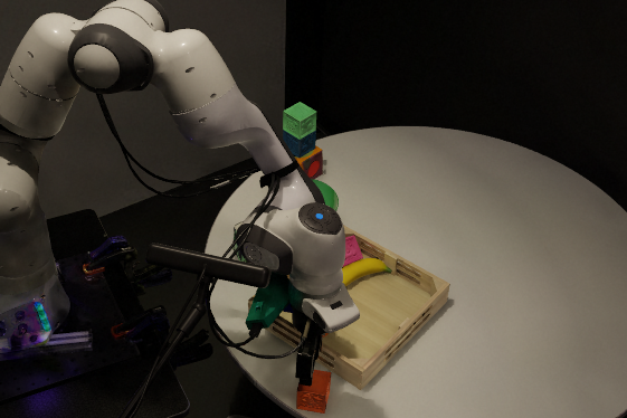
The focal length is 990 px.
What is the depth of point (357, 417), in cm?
179.9
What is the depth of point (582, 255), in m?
2.184
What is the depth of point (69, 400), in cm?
172.4
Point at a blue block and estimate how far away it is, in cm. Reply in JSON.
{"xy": [310, 141], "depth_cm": 226.9}
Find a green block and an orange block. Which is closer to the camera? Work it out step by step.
Green block: at (301, 127), depth: about 221.9 cm
Orange block: at (315, 397), depth: about 177.8 cm
Comparison: 177.8 < 221.9
Closer: orange block
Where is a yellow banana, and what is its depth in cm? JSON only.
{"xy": [376, 267], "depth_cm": 207.2}
